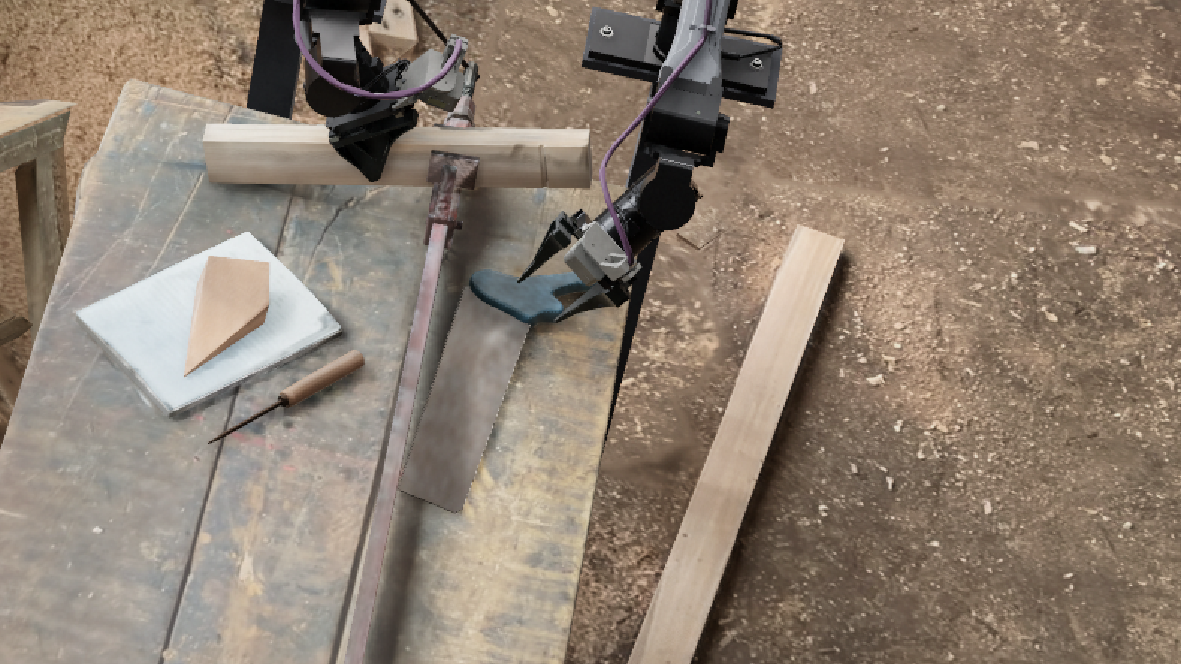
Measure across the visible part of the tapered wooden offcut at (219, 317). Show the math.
Physical span ≈ 7.7 cm
Edge pixels: (193, 314), (263, 324)
Span in the image = √((263 − 193)² + (324 − 314)²) = 71 px
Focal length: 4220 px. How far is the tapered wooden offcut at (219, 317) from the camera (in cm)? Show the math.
Depth = focal length × physical span / span in the image = 4220 × 7.7 / 71 = 457.7 cm
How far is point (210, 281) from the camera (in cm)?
444.9
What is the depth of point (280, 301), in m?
4.481
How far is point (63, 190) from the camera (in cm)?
508.0
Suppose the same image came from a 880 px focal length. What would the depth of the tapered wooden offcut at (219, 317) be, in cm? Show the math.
Depth = focal length × physical span / span in the image = 880 × 7.7 / 71 = 95.4 cm
